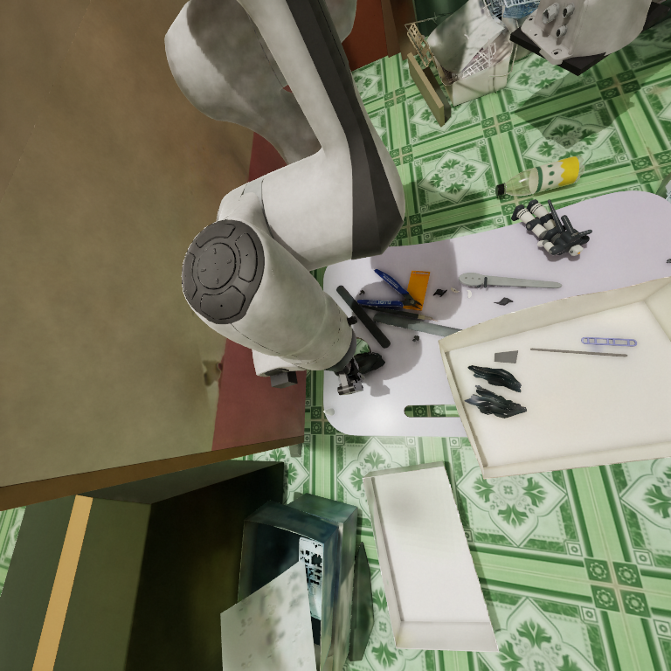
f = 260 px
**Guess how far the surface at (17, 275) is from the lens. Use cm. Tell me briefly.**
The surface at (17, 275) sits about 26.3 cm away.

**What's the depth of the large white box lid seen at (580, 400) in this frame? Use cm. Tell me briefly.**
Roughly 39.1 cm.

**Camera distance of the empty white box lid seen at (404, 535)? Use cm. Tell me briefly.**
Somewhere near 64.1 cm.

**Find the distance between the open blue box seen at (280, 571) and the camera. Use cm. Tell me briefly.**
About 56.7 cm from the camera.

